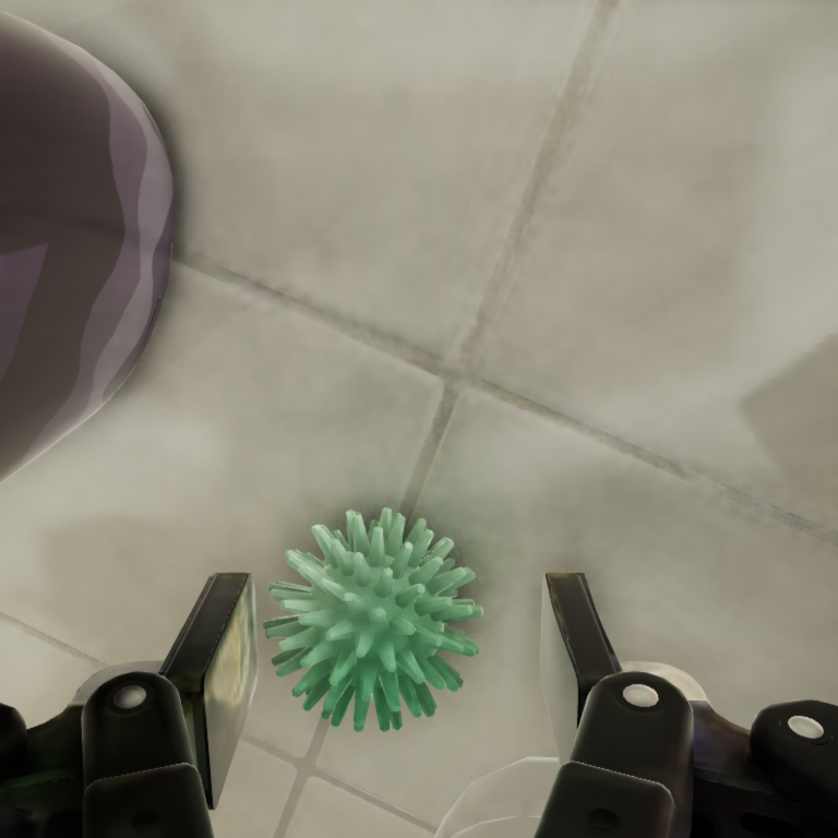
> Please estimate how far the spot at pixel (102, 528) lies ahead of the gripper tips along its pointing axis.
1.6 inches
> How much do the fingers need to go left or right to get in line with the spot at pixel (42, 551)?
3.3 inches left
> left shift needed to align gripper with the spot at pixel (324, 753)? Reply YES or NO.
YES
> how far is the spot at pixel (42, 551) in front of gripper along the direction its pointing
1.8 inches
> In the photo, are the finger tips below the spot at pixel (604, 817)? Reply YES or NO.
NO
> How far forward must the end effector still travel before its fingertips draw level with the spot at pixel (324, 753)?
1.4 inches
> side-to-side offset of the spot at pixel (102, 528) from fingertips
2.6 inches left
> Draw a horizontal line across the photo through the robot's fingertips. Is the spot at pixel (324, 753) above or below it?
below
